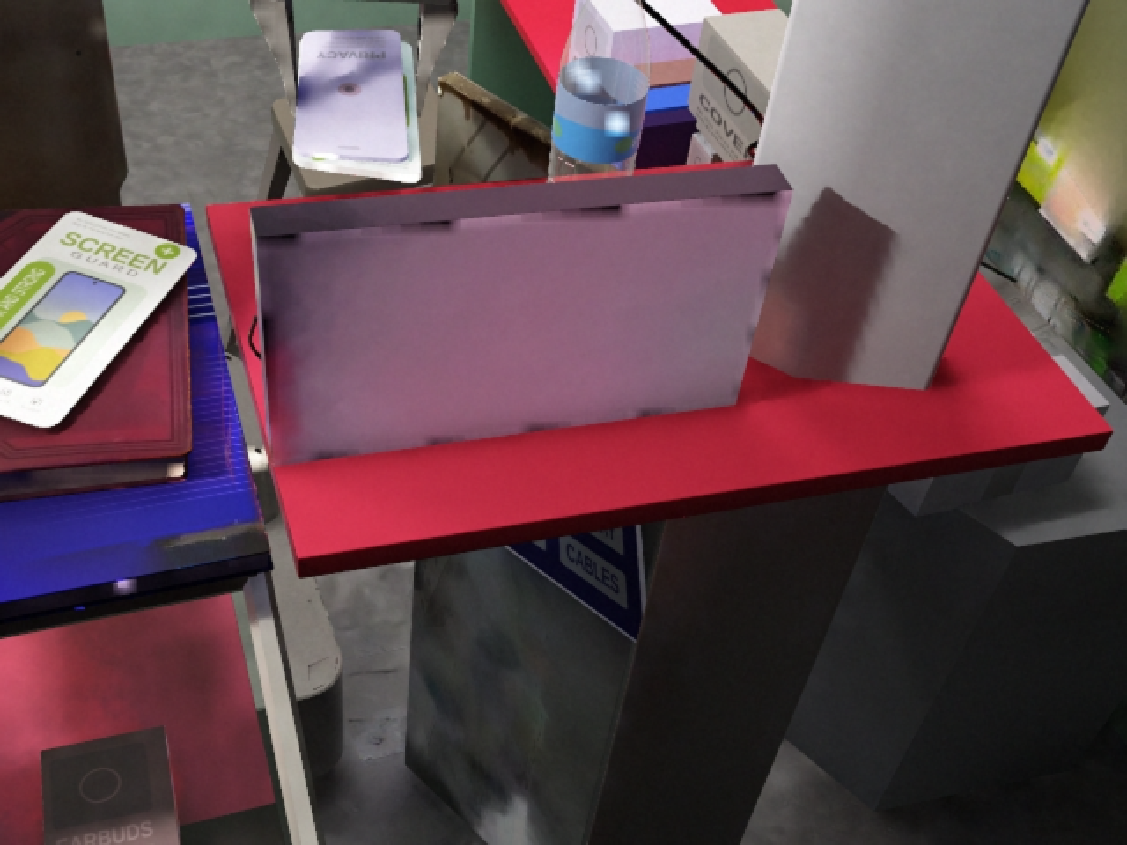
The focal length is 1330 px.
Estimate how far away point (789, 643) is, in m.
1.017
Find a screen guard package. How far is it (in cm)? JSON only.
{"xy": [80, 284], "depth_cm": 74.8}
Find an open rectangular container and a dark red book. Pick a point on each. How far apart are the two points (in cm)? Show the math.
Open rectangular container: at (511, 284), depth ≈ 67.6 cm
Dark red book: at (147, 402), depth ≈ 69.9 cm
Offset in the image plane ≈ 20.1 cm
Depth offset = 69.9 − 67.6 = 2.3 cm
Distance = √(offset in the image plane² + depth offset²) = √(20.1² + 2.3²) = 20.2 cm
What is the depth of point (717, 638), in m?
1.014
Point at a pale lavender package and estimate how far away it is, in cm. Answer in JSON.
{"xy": [367, 64], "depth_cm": 85.7}
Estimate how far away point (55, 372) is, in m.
0.697
